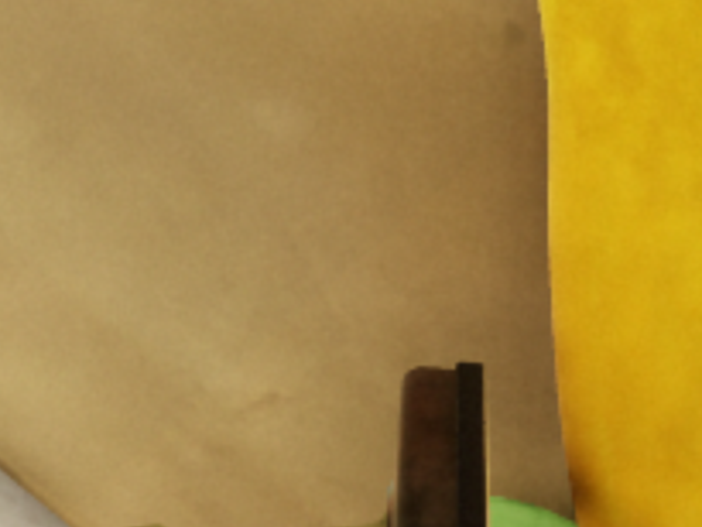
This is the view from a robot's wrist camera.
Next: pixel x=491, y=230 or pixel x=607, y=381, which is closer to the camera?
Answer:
pixel x=607, y=381
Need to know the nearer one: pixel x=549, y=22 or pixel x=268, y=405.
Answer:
pixel x=549, y=22
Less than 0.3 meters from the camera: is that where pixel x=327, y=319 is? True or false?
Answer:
true
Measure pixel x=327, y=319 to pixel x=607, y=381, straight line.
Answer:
0.048 meters
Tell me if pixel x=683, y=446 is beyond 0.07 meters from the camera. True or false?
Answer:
true
